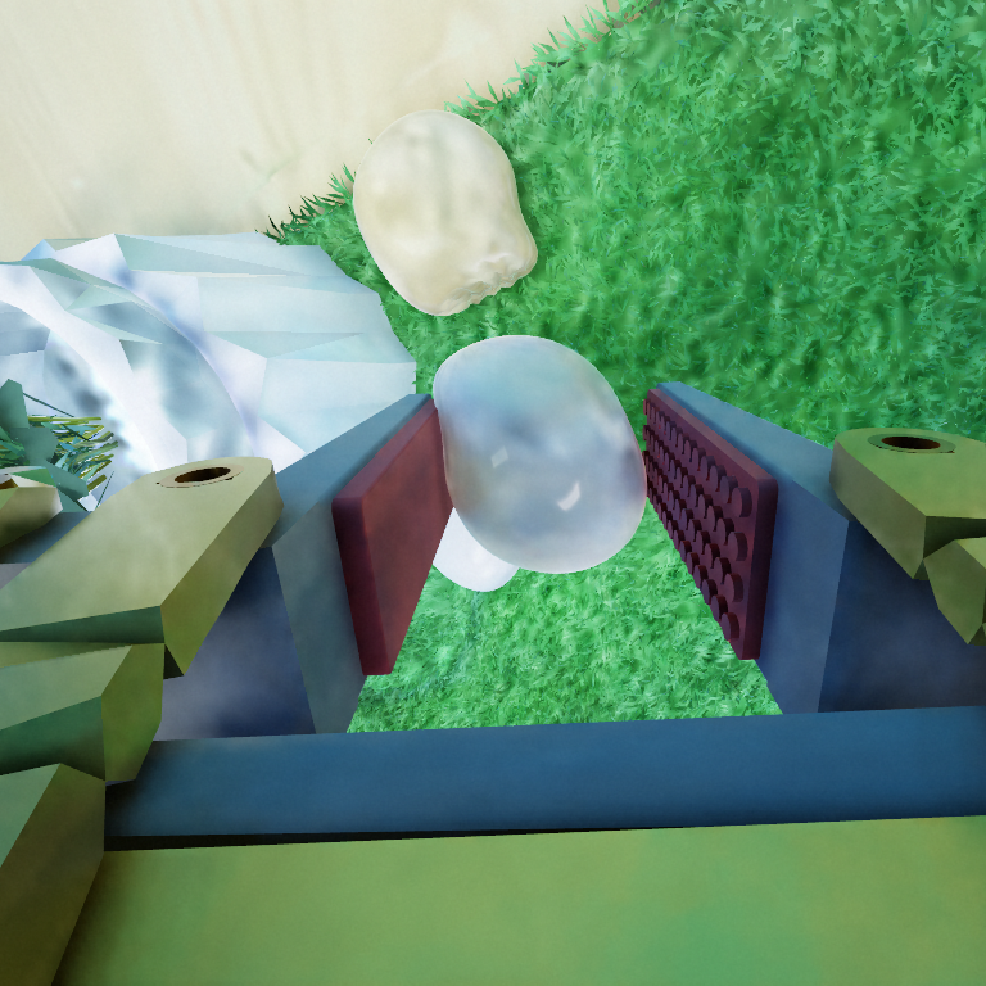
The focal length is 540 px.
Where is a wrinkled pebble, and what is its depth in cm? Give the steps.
Pixel: (416, 167)
Edge pixels: (367, 246), (513, 173)
Span in the image = √((513 − 367)² + (246 − 173)²) = 163 px
Actual span ≈ 3.6 cm
Depth = focal length × actual span ÷ span in the image = 540 × 3.6 ÷ 163 = 11.9 cm
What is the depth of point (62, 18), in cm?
15.3
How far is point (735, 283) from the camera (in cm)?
12.4
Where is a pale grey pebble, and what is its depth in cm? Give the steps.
Pixel: (520, 498)
Edge pixels: (525, 335), (560, 573)
Span in the image = √((560 − 525)² + (573 − 335)²) = 241 px
Actual span ≈ 4.5 cm
Depth = focal length × actual span ÷ span in the image = 540 × 4.5 ÷ 241 = 10.1 cm
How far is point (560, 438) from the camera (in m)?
0.09
